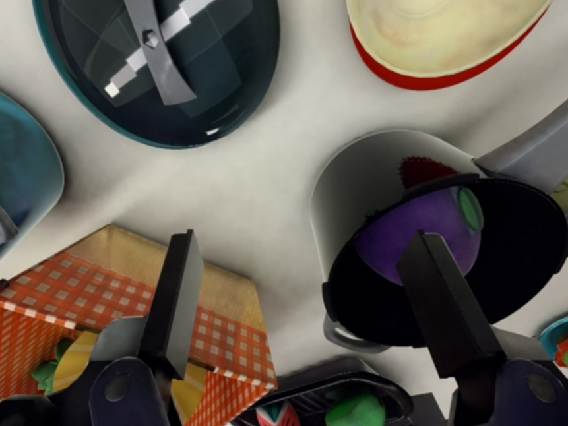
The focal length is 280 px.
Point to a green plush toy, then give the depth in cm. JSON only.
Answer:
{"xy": [351, 416], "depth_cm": 37.0}

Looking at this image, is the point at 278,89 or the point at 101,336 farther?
the point at 278,89

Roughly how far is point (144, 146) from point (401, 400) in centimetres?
40.1

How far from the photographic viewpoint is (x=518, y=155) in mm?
121

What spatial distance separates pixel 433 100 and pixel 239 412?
259 millimetres

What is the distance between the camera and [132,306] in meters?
0.179

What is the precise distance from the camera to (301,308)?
30.4cm

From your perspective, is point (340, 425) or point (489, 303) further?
point (340, 425)

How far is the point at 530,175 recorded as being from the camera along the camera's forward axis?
0.413 ft

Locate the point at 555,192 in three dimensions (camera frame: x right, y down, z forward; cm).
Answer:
(14.8, -1.2, 16.4)

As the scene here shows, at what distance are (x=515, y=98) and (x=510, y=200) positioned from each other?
0.070m

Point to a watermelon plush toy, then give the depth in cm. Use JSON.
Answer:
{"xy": [281, 419], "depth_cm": 37.2}

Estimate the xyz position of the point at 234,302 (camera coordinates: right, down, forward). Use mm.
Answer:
(-43, 74, 235)

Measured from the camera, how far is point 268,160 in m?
0.201

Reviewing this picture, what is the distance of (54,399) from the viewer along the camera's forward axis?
58mm

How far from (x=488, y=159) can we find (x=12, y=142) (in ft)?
0.828

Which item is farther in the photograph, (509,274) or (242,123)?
(509,274)

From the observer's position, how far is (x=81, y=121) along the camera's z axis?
0.180 m

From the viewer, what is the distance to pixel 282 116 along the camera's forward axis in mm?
182
